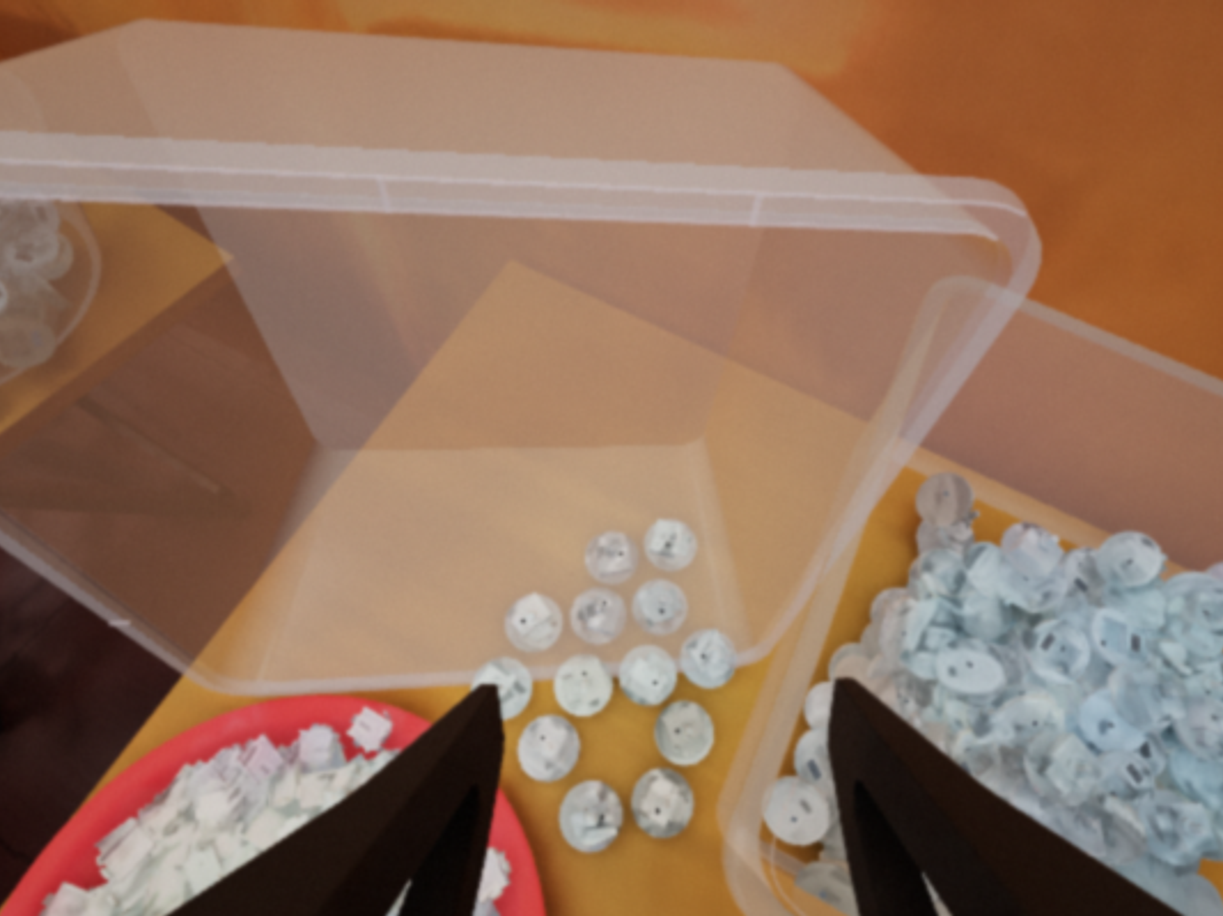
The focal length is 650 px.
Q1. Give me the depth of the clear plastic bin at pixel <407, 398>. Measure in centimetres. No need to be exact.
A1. 37

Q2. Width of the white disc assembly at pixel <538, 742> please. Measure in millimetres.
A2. 33

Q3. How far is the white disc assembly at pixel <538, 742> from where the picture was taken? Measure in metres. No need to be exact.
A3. 0.34

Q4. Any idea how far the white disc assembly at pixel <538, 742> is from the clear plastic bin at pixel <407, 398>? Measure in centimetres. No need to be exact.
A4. 20

